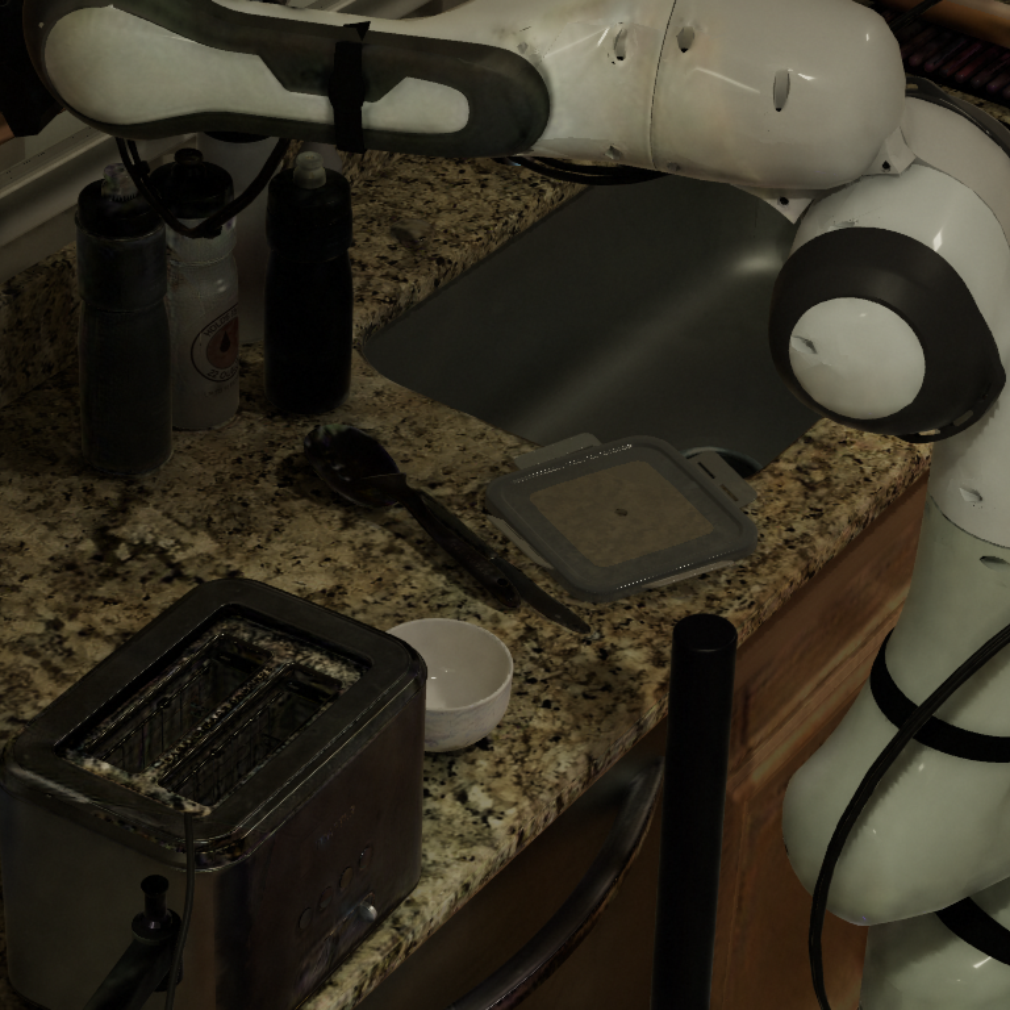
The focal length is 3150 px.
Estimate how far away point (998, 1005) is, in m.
1.78
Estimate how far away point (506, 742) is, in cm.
227.9
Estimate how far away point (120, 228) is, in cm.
238.4
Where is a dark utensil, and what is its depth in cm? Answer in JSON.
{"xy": [360, 467], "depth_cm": 253.6}
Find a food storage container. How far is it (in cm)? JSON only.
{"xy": [575, 506], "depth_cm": 251.1}
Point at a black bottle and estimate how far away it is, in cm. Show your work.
Location: (292, 334)
Opposite edges: (263, 311), (353, 311)
Span in pixels = 353 - 263 = 90 px
Actual span ≈ 7.3 cm
Distance from the camera = focal length × actual span / span in pixels = 3150 × 7.3 / 90 = 255.5 cm
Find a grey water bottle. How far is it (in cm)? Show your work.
Location: (120, 326)
Opposite edges: (78, 351), (170, 348)
Span in pixels = √((170 - 78)² + (351 - 348)²) = 92 px
Actual span ≈ 7.1 cm
Distance from the camera = focal length × actual span / span in pixels = 3150 × 7.1 / 92 = 243.1 cm
